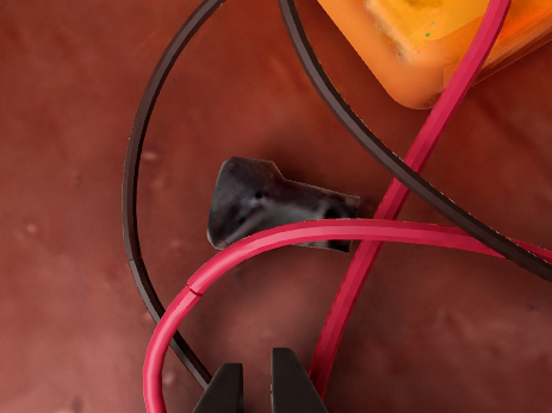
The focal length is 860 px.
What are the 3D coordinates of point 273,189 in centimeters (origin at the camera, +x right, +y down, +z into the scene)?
(0.0, -0.3, 14.3)

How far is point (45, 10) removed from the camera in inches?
6.83

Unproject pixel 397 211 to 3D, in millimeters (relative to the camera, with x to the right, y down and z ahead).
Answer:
(18, 1, 129)

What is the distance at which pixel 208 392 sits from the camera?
0.116m

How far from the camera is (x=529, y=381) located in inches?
5.63

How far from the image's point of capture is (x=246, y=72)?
0.541ft

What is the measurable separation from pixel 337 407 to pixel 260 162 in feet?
0.143

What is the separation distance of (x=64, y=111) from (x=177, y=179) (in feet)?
0.088

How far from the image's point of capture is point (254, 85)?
164 mm

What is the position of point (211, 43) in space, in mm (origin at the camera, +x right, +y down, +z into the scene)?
(-13, -32, 167)

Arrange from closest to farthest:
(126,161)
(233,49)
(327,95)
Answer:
(327,95)
(126,161)
(233,49)

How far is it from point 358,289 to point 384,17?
4.5 cm

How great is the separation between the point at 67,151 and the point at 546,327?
9.3 centimetres

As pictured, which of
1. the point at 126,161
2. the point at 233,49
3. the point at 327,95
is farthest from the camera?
the point at 233,49

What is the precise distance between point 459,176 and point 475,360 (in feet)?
0.108

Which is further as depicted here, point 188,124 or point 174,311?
point 188,124

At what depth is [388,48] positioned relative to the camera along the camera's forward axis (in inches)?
5.60

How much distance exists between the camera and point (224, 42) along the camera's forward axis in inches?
6.59

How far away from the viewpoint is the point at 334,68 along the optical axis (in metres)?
0.163

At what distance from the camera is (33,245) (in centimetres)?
15.9

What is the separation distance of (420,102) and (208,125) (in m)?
0.040

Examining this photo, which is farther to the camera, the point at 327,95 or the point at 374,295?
the point at 374,295
